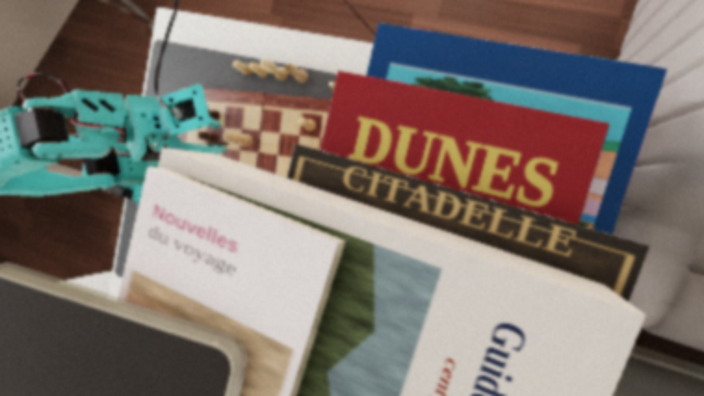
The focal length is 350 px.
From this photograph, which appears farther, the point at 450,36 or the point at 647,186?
the point at 647,186

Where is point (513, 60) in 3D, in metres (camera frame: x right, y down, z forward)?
(0.136, -0.114, 0.281)

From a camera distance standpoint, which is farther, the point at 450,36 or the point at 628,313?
the point at 450,36

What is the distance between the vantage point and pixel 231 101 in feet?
1.77

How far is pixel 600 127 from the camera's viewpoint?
20.4 centimetres

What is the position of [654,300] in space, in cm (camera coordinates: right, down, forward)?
(44.8, 15.1, 46.0)

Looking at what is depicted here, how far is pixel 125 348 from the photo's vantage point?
17.2 cm

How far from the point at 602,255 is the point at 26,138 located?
47.5 cm

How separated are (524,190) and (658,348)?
118.2 cm

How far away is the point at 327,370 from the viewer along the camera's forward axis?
16.6 cm

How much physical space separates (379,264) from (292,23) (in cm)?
141.5

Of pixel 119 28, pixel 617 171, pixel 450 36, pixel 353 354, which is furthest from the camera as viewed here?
pixel 119 28

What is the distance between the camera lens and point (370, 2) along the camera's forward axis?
126.5 centimetres

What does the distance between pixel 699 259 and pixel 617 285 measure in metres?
0.67

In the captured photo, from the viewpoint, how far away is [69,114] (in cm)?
39.5

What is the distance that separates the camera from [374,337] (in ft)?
0.51

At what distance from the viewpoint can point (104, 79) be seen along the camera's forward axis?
1.71m

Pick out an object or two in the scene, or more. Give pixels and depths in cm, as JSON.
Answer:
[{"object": "thick paperback", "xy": [493, 389], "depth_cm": 13.8}, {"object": "phone", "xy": [101, 343], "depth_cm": 17.4}]
